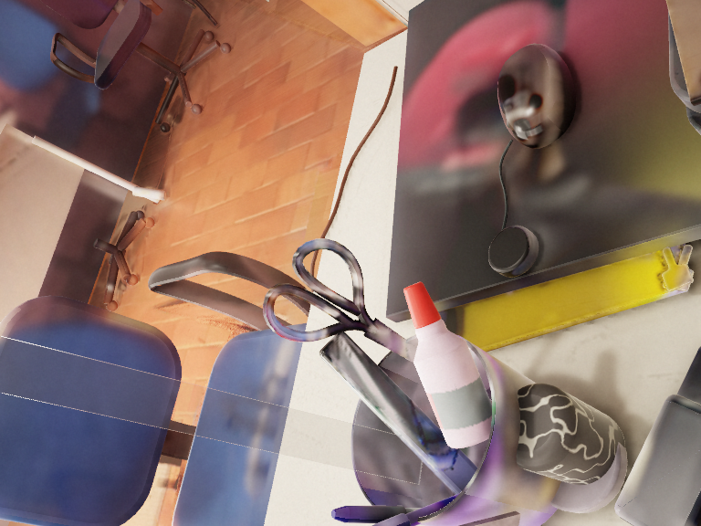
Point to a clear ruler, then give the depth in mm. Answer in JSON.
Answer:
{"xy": [336, 445], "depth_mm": 440}

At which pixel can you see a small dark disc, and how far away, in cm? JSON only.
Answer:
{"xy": [514, 252], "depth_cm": 50.0}

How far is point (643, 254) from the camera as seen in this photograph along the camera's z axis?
453mm

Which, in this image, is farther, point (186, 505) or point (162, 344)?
point (162, 344)

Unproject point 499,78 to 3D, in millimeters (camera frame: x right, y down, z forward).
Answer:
(121, -150, 565)

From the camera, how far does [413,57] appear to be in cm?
73.0

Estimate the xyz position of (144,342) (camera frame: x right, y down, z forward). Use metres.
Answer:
(-0.417, 0.162, 1.416)

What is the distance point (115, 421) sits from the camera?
135.2cm

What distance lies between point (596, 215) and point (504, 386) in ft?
0.484

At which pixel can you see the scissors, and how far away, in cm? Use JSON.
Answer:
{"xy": [377, 332], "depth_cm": 45.5}

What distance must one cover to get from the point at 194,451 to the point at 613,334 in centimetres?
106.4

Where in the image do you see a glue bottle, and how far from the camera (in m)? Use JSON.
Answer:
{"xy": [445, 372], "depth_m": 0.391}

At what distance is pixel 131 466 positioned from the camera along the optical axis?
1.351 meters

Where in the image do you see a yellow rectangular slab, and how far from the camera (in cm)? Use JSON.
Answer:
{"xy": [499, 321], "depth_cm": 52.3}

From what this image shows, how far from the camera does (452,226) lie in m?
0.581

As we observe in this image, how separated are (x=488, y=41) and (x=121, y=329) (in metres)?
1.011

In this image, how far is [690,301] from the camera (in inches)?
16.91

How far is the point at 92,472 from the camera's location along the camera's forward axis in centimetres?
130.9

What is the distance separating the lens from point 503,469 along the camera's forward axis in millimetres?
393

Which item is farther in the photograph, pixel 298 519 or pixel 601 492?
pixel 298 519

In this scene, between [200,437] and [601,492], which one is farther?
[200,437]

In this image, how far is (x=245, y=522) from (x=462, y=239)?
30.82 inches
